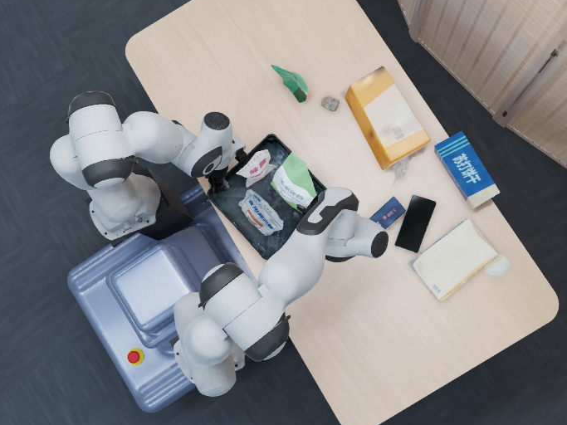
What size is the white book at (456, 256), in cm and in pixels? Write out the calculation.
Physical size: about 21.4 cm
Edges: (424, 283), (482, 235)
Apparent size = sqrt((482 - 424)^2 + (283 - 235)^2) = 75 px
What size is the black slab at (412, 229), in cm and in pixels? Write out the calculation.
Physical size: about 16.2 cm
Edges: (405, 249), (425, 197)
Apparent size = sqrt((425 - 405)^2 + (249 - 197)^2) = 56 px
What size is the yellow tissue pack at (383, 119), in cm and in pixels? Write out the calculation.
Physical size: about 27.1 cm
Edges: (358, 79), (408, 157)
Apparent size = sqrt((408 - 358)^2 + (157 - 79)^2) = 93 px
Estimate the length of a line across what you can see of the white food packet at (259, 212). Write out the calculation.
Physical size: about 13.7 cm
Edges: (244, 198), (277, 230)
Apparent size = sqrt((277 - 244)^2 + (230 - 198)^2) = 46 px
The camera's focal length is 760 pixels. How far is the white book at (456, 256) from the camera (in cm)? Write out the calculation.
Distance = focal length * physical size / apparent size = 760 * 21.4 / 75 = 216.9 cm
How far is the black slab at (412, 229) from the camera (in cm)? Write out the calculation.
Distance = focal length * physical size / apparent size = 760 * 16.2 / 56 = 219.9 cm
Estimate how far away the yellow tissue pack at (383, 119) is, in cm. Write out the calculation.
Distance = focal length * physical size / apparent size = 760 * 27.1 / 93 = 221.5 cm
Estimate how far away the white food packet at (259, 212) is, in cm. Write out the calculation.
Distance = focal length * physical size / apparent size = 760 * 13.7 / 46 = 226.3 cm
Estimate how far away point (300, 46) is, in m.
2.340
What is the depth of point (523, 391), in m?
2.750
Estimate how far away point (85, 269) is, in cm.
269.0
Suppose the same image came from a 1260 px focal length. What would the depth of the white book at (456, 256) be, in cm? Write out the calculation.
Distance = focal length * physical size / apparent size = 1260 * 21.4 / 75 = 359.5 cm
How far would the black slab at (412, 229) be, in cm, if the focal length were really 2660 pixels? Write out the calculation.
Distance = focal length * physical size / apparent size = 2660 * 16.2 / 56 = 769.5 cm
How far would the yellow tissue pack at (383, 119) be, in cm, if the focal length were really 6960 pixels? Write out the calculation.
Distance = focal length * physical size / apparent size = 6960 * 27.1 / 93 = 2028.1 cm
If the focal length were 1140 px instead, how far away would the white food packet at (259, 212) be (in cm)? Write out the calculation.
Distance = focal length * physical size / apparent size = 1140 * 13.7 / 46 = 339.5 cm
